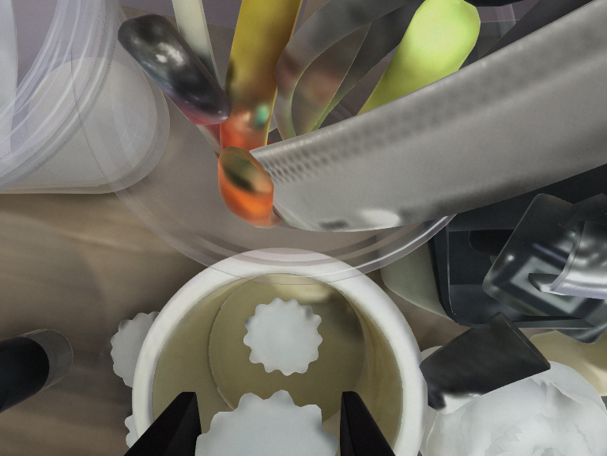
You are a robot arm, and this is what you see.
What is the Euclidean distance between the white scalloped disc @ (281, 323) and the point at (531, 295)?
[A] 6.0 in
[B] 4.1 in
B
how much deeper in the frame is the white scalloped disc @ (281, 323) than the point at (141, 39)
[A] 3.6 in
[B] 6.5 in
[C] 2.0 in
A
What's the depth to the long curved grey strip @ (443, 134)?
[A] 3.3 in
[B] 6.2 in
A
